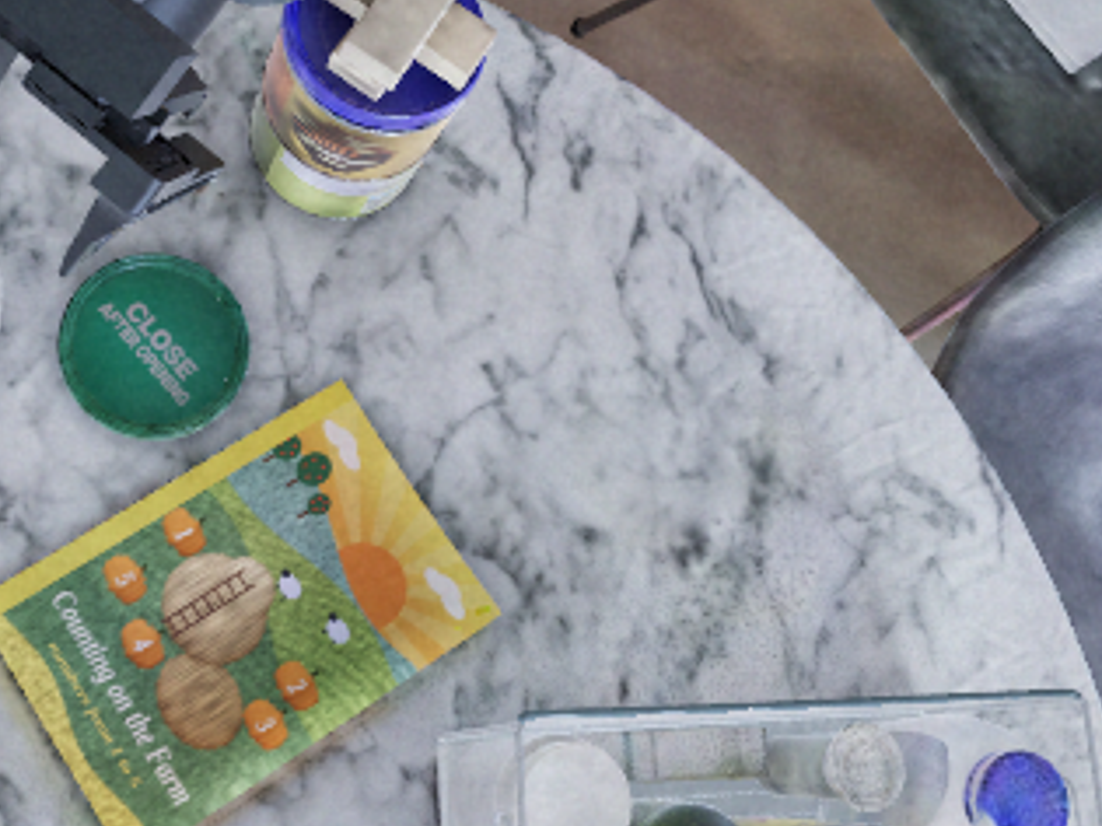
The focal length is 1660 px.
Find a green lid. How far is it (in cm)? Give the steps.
Pixel: (176, 369)
Opposite edges: (87, 413), (219, 280)
Size in the image = sqrt((219 - 87)^2 + (413 - 280)^2) = 187 px
Physical size: about 8.6 cm
Depth = focal length * physical size / size in the image = 1660 * 8.6 / 187 = 76.3 cm
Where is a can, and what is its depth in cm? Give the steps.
Pixel: (397, 152)
Opposite edges: (262, 90), (426, 154)
Size in the image = sqrt((426 - 262)^2 + (154 - 90)^2) = 176 px
Physical size: about 7.8 cm
Depth = focal length * physical size / size in the image = 1660 * 7.8 / 176 = 73.6 cm
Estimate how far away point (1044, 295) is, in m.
1.124
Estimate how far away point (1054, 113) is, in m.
1.294
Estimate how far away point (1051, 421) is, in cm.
120.8
